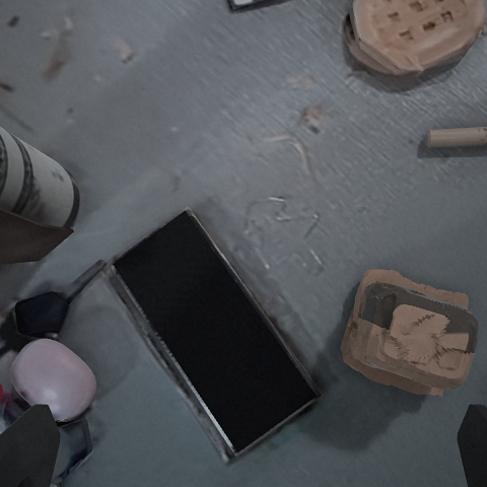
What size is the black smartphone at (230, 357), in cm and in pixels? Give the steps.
Actual size ≈ 16.5 cm
Endpoints: (145, 237), (279, 426)
Size in pixels = √((279 − 145)² + (426 − 237)²) = 232 px
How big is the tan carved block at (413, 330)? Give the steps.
Actual size ≈ 7.2 cm
Endpoints: (395, 386), (428, 285)
Size in pixels = √((428 − 395)² + (386 − 285)²) = 106 px
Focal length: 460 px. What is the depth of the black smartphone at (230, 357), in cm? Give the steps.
Distance from the camera = focal length × actual size / size in pixels = 460 × 16.5 / 232 = 32.7 cm
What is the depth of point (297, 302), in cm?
33.5
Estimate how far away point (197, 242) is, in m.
0.337
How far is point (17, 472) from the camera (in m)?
0.095
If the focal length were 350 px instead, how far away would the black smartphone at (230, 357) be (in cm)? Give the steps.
Distance from the camera = focal length × actual size / size in pixels = 350 × 16.5 / 232 = 24.9 cm
